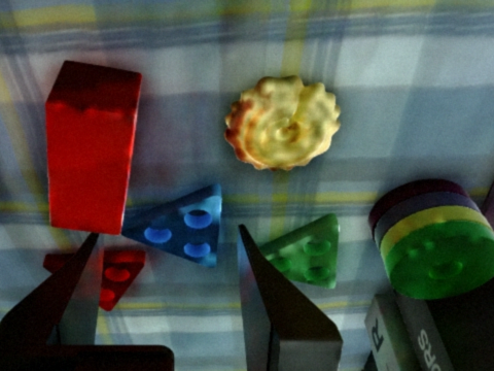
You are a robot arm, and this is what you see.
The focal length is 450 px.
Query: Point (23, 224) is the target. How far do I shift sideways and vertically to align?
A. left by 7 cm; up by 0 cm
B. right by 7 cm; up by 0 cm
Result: A.
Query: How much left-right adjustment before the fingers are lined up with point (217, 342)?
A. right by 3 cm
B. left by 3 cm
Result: A.
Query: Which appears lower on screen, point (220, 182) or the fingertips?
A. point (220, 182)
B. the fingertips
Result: B.
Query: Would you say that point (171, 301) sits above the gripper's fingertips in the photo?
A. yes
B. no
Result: B.
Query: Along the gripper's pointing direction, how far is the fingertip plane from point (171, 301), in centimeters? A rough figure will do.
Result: 3 cm
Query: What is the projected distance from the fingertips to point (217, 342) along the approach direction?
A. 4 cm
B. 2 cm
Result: A.
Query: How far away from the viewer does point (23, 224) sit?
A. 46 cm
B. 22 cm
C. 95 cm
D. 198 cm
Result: B.
